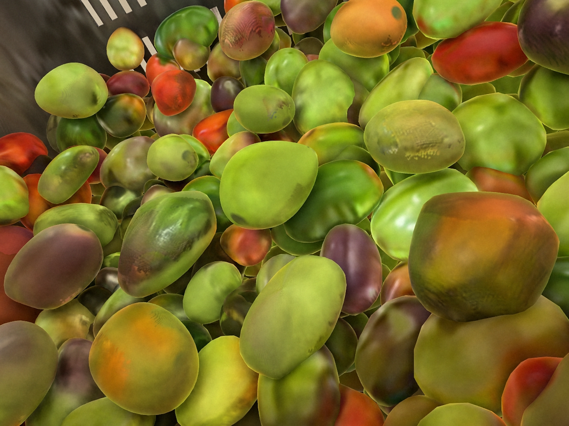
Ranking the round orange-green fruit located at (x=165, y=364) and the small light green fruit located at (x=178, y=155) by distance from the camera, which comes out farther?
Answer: The small light green fruit.
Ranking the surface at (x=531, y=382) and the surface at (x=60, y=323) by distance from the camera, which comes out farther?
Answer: The surface at (x=60, y=323).
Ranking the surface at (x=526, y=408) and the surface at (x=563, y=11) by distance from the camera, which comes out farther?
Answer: The surface at (x=563, y=11).
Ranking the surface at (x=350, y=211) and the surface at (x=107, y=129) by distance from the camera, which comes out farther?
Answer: The surface at (x=107, y=129).
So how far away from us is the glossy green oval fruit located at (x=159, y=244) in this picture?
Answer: 19.6 centimeters.
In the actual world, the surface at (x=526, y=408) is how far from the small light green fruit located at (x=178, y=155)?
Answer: 21.8 centimeters.
